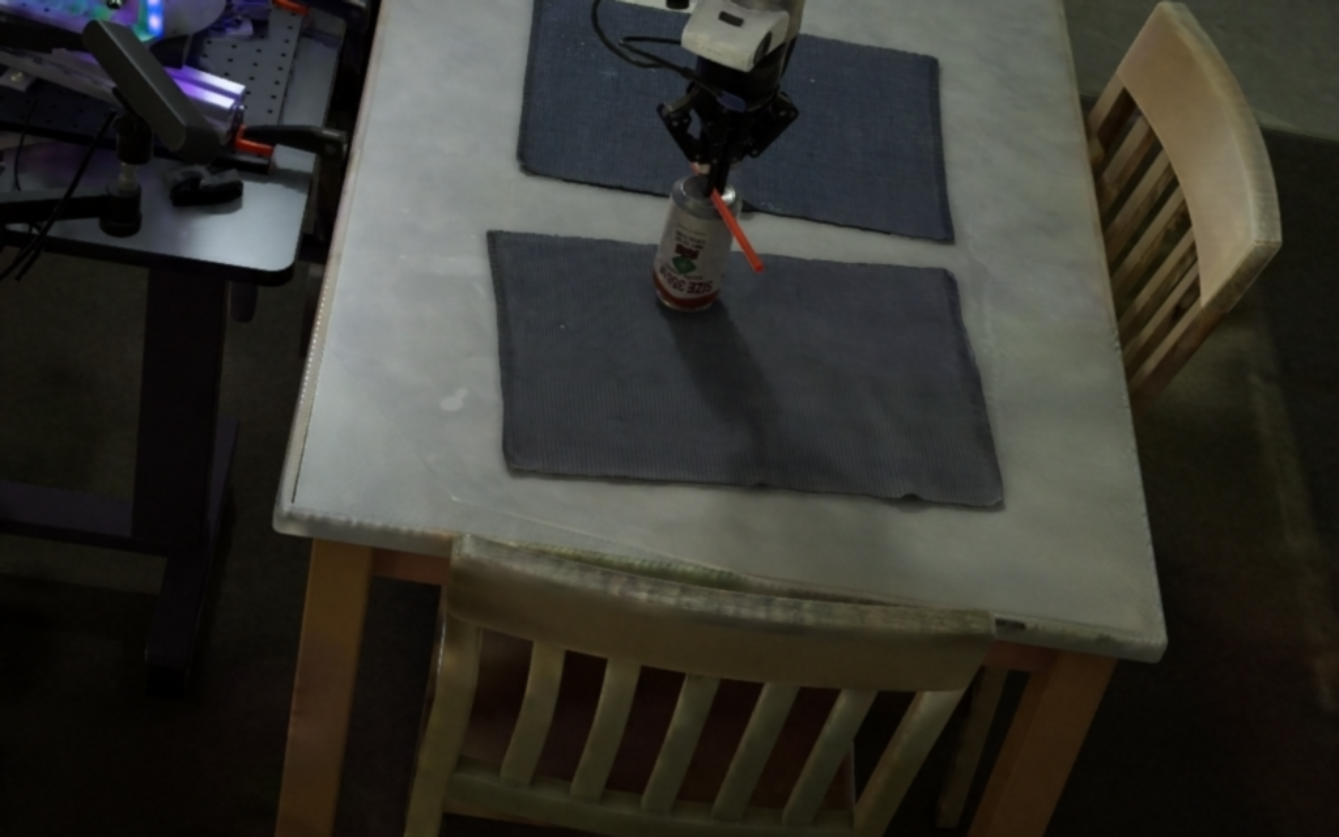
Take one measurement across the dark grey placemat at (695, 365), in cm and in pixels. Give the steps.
True size ≈ 44.7 cm
Edge pixels: (498, 350), (981, 387)
Apparent size = √((981 - 498)² + (387 - 350)²) = 484 px
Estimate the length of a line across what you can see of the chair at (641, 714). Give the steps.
True size ≈ 41.0 cm
Edge pixels: (427, 683), (926, 757)
Apparent size = √((926 - 427)² + (757 - 683)²) = 504 px
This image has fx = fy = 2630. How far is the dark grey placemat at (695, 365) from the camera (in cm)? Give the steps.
Depth = focal length · true size / apparent size = 2630 · 44.7 / 484 = 242.9 cm
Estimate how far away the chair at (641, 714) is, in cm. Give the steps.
Depth = focal length · true size / apparent size = 2630 · 41.0 / 504 = 213.9 cm
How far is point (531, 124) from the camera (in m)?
2.603
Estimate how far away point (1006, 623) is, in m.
2.201
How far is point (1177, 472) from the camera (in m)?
3.585
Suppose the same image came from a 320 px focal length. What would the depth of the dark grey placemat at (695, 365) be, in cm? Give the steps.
Depth = focal length · true size / apparent size = 320 · 44.7 / 484 = 29.6 cm
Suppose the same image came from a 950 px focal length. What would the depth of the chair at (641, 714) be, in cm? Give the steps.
Depth = focal length · true size / apparent size = 950 · 41.0 / 504 = 77.3 cm
